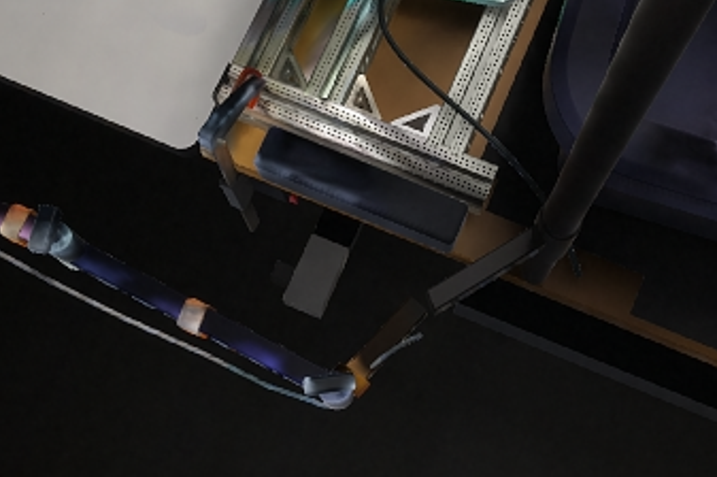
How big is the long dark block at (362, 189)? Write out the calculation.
True size ≈ 20.0 cm
Opposite edges: (259, 148), (461, 230)
Size in pixels = √((461 - 259)² + (230 - 148)²) = 218 px
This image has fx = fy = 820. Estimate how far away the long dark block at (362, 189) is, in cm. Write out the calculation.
Depth = focal length · true size / size in pixels = 820 · 20.0 / 218 = 75.2 cm
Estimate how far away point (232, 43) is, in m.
0.828
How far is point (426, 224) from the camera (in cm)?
75.0
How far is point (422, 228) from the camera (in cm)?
75.0
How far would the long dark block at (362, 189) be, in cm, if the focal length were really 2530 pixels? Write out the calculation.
Depth = focal length · true size / size in pixels = 2530 · 20.0 / 218 = 232.1 cm
